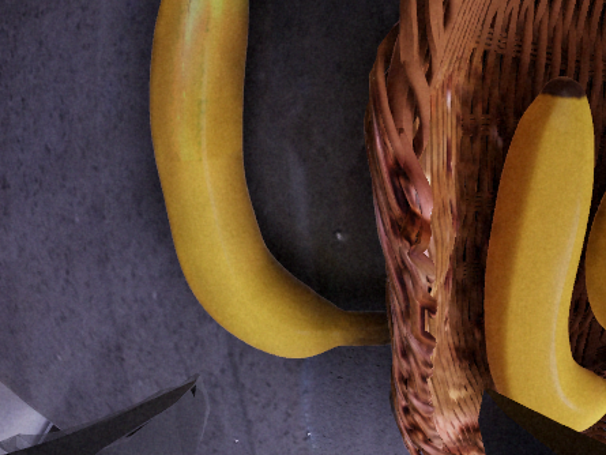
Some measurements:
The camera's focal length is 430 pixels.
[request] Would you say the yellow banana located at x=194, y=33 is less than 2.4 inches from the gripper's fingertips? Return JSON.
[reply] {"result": false}
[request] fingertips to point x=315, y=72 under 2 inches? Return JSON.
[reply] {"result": false}
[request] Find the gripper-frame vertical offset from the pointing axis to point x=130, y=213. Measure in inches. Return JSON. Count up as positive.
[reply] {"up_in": 0.3}
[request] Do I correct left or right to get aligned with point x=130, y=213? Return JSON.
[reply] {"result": "left"}
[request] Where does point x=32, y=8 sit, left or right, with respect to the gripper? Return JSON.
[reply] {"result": "left"}
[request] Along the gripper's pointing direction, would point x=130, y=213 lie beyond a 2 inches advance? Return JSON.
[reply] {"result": true}
